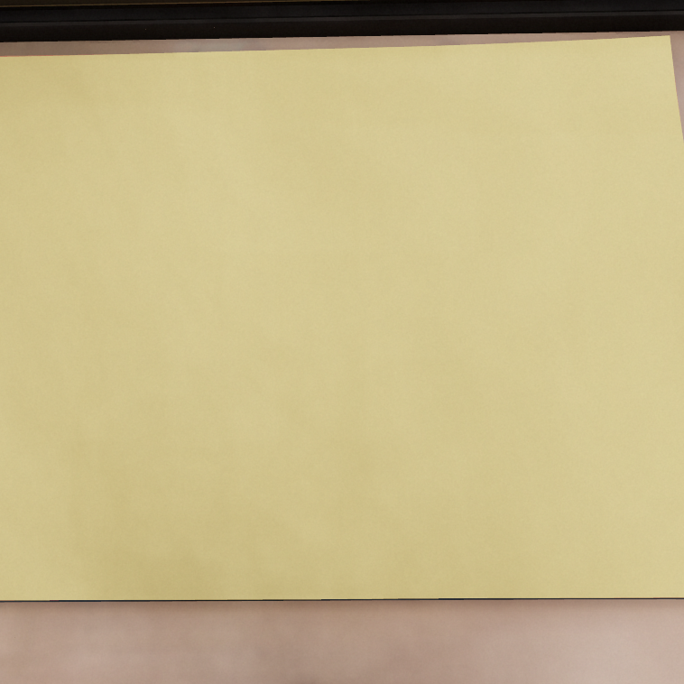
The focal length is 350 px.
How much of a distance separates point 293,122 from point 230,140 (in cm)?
2.8

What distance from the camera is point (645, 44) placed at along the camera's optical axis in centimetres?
20.4

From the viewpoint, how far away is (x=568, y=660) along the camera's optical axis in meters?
0.114

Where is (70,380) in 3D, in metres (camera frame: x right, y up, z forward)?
(-0.109, -0.018, 0.125)

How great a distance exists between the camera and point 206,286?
0.145m

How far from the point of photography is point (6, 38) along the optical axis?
7.09 inches

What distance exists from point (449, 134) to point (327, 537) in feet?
0.567

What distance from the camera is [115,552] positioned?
0.103 metres

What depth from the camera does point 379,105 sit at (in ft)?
0.598

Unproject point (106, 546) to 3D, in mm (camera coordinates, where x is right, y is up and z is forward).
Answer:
(-88, -76, 104)

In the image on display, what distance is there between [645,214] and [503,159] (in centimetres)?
6.1

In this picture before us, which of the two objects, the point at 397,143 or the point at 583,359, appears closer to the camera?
the point at 583,359

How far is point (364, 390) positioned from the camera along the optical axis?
137mm

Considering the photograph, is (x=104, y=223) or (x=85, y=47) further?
(x=85, y=47)

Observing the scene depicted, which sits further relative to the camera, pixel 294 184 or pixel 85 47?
pixel 85 47

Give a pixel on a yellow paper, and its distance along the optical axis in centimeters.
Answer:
(217, 405), 12.8 centimeters

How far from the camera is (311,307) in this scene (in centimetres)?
14.7
